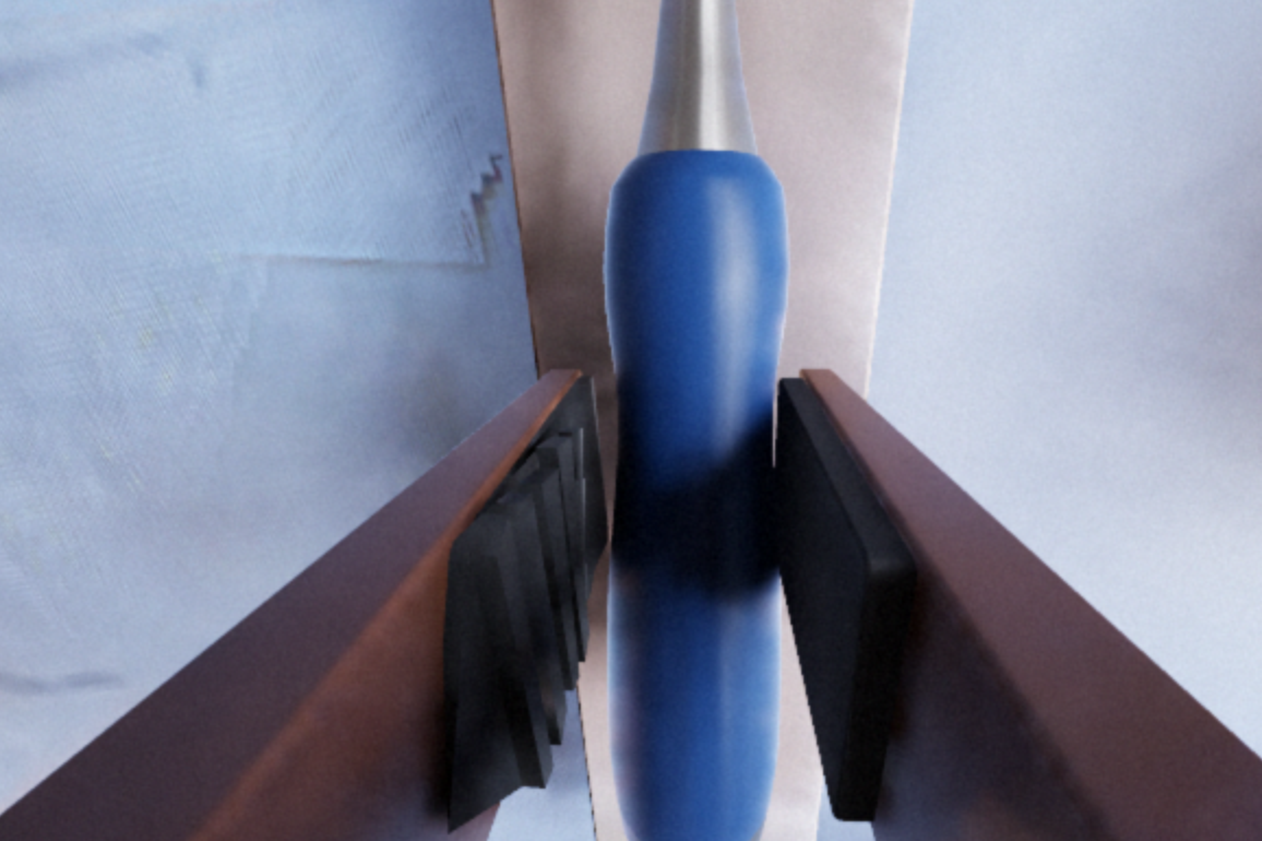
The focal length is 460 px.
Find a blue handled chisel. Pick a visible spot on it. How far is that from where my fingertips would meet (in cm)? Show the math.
Where the fingertips would meet: at (690, 459), depth ≈ 6.6 cm
Blue handled chisel: at (715, 293), depth ≈ 4.5 cm
Ahead = object depth - fingertip depth = 4.5 - 6.6 = -2.1 cm
Right of the fingertips ≈ 0.2 cm
Down from the fingertips ≈ -2.0 cm
Straight-line distance = √(ahead² + right² + down²) = √((-2.1)² + 0.2² + (-2.0)²) = 2.9 cm
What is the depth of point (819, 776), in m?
0.118
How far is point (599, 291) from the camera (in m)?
0.081
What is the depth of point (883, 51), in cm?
6.7
